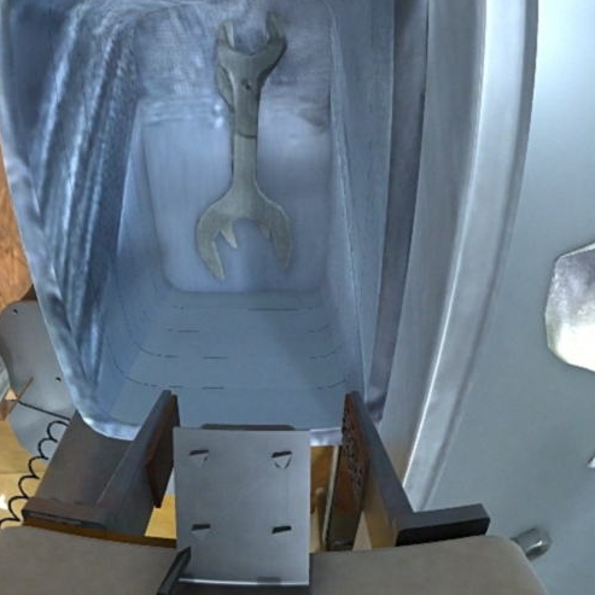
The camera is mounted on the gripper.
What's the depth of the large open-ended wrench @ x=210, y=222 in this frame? I'd estimate 595 millimeters.
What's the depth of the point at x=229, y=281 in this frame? I'd estimate 659 millimeters.
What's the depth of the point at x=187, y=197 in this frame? I'd estimate 595 millimeters.
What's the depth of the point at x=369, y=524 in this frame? I'd estimate 140 millimeters.
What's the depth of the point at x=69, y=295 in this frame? I'd estimate 379 millimeters.
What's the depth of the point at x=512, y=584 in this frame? I'd estimate 80 millimeters.
